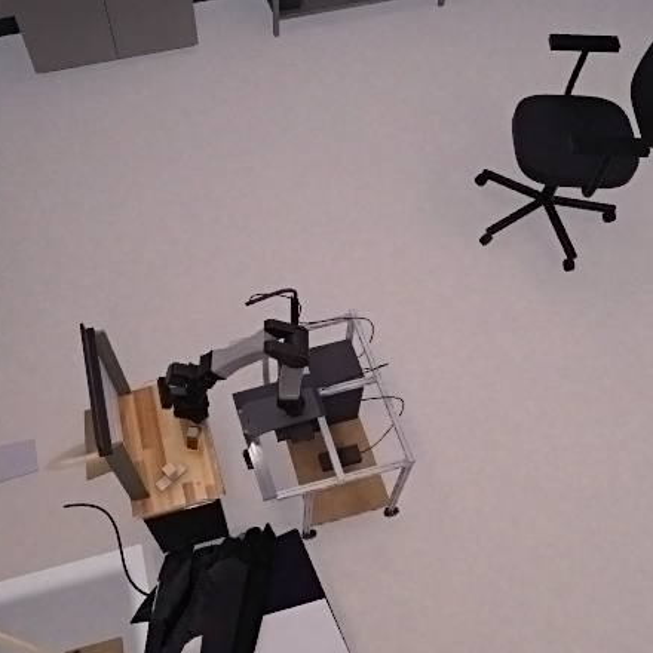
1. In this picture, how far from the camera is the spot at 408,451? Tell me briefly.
Estimated at 1.92 meters.
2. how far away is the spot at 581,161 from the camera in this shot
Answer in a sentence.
It's about 2.68 meters away.
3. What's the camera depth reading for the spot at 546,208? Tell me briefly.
Roughly 3.04 meters from the viewpoint.
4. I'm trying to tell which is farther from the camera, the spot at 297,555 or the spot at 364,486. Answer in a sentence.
It would be the spot at 364,486.
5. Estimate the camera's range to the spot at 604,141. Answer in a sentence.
That's 2.43 meters.
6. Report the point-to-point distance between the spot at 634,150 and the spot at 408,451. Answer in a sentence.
I'd say 1.36 meters.
